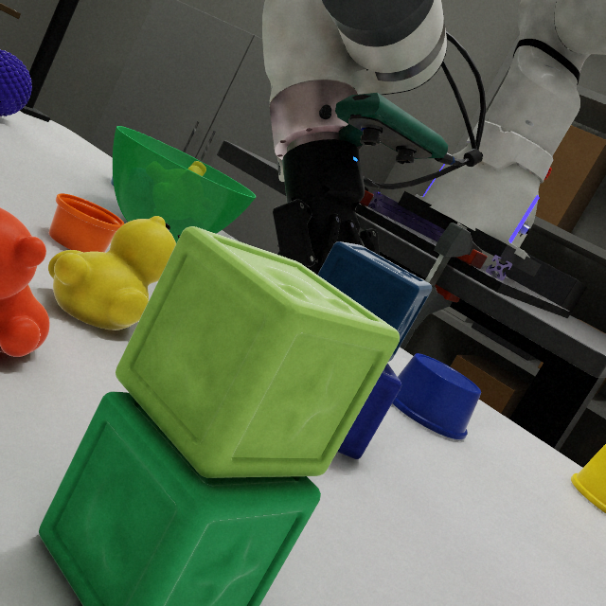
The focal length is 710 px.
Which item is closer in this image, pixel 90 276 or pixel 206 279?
pixel 206 279

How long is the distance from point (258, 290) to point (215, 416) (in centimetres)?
3.6

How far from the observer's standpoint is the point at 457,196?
3.206 feet

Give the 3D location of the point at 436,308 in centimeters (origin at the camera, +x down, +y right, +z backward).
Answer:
(0.6, 16.2, -86.1)

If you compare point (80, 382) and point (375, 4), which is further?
point (375, 4)

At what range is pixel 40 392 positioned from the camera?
0.311 meters

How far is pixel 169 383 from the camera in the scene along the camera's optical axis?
20.7 cm

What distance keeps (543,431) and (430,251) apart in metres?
0.402

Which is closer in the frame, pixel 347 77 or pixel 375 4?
pixel 375 4

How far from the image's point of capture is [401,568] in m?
0.324

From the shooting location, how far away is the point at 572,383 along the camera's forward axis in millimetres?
1091

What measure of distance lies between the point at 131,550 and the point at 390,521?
197 millimetres

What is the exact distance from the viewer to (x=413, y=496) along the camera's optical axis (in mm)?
412

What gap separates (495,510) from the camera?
0.459m

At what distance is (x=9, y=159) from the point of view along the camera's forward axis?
2.348ft

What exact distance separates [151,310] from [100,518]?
6.2cm

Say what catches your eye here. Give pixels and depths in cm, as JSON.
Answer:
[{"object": "yellow duck toy", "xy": [131, 262], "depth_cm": 42.3}, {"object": "dark blue cup", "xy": [441, 399], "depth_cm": 55.5}, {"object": "light green block", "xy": [266, 375], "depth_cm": 18.6}]

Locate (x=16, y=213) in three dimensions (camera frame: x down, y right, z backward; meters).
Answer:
(-0.069, -0.221, -0.549)
